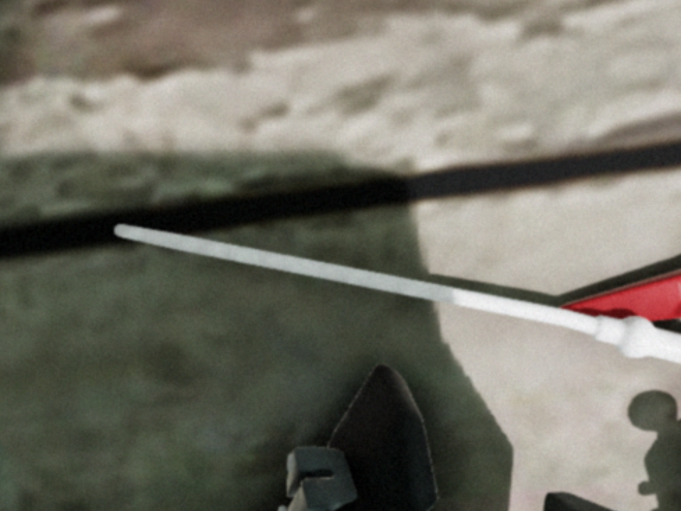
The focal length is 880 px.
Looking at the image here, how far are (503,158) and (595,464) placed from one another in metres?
0.04

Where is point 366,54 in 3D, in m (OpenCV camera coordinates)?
(0.003, -0.023, 0.101)

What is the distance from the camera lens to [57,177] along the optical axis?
0.10 m

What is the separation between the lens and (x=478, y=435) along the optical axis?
0.377 feet

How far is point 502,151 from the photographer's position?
10.4cm

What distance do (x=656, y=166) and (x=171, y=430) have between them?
0.226ft

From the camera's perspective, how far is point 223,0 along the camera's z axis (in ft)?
0.32

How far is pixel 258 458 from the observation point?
11.5 cm

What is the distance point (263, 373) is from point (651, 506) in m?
0.06

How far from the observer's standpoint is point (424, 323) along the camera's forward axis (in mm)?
110

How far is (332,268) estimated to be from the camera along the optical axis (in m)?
0.10

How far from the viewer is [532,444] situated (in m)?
0.12

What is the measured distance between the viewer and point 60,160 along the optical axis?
10.3cm

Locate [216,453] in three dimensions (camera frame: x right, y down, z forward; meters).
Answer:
(-0.016, 0.026, 0.115)

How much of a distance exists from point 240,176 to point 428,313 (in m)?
0.03

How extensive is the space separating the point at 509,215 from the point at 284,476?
0.04 metres

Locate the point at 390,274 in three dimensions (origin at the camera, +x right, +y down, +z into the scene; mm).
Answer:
(6, 2, 108)

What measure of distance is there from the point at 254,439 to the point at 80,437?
0.02m
